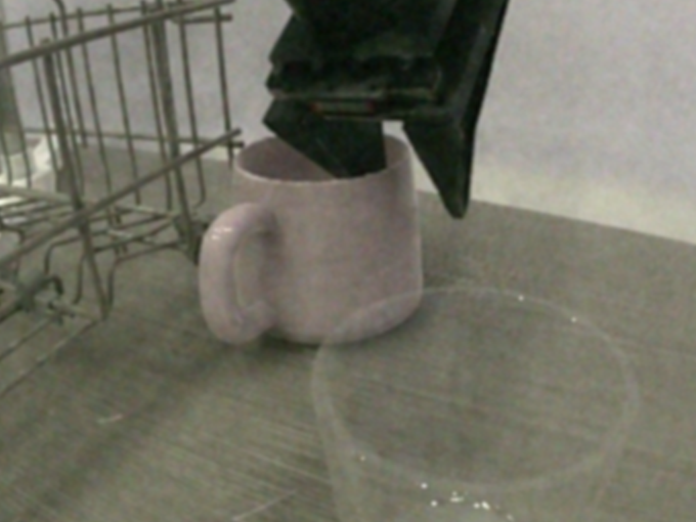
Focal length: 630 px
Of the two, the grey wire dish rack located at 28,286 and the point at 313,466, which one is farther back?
The grey wire dish rack located at 28,286.
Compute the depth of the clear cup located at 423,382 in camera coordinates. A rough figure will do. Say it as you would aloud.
Twenty centimetres.
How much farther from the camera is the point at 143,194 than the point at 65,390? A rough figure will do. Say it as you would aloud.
Twenty-three centimetres.
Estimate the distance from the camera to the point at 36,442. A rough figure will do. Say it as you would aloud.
Twenty-six centimetres.
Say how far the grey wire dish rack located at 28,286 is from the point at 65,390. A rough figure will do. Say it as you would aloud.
Five centimetres.
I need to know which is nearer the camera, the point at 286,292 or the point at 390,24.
The point at 390,24.
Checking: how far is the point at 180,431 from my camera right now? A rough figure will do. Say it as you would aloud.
Twenty-seven centimetres.
